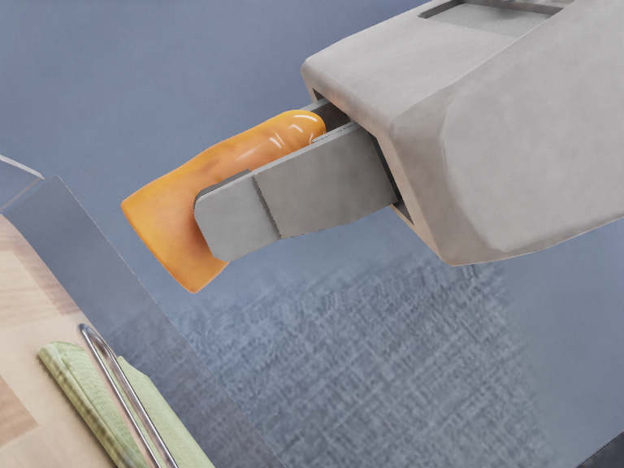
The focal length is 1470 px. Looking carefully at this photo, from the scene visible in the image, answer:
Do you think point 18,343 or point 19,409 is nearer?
point 19,409

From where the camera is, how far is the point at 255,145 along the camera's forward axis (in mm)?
388

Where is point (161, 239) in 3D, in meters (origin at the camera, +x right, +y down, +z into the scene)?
(-0.039, 0.001, 0.381)

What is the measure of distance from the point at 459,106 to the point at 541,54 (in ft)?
0.065

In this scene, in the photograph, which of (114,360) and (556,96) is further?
(114,360)

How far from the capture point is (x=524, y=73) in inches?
11.73

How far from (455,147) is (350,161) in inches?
2.53

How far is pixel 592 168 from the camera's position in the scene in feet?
0.996

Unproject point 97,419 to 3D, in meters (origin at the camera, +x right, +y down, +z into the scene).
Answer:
(-0.066, 0.057, 0.449)

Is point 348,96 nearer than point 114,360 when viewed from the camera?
Yes

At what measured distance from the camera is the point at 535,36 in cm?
30.1

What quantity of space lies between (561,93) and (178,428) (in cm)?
27.4

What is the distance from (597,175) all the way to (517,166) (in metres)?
0.018

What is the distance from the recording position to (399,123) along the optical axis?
0.303 m

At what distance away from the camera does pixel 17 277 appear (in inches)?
20.25

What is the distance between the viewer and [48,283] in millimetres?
557

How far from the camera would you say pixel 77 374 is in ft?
1.490
